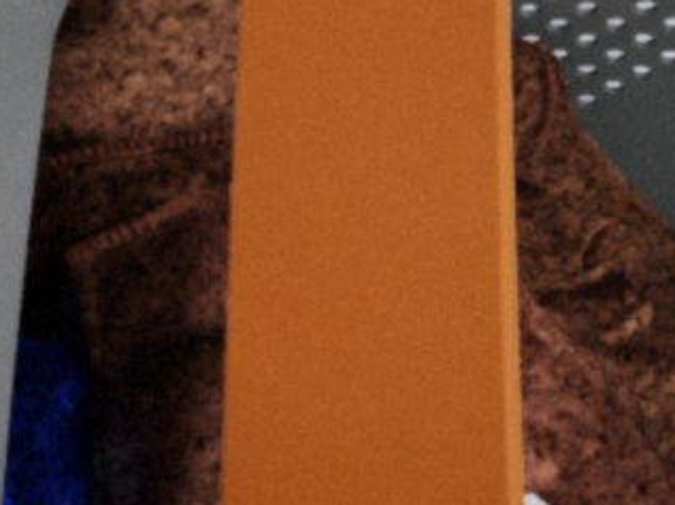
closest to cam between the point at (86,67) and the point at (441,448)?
the point at (441,448)
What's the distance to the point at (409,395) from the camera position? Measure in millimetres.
115 mm
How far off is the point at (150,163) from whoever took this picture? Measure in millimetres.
326 mm
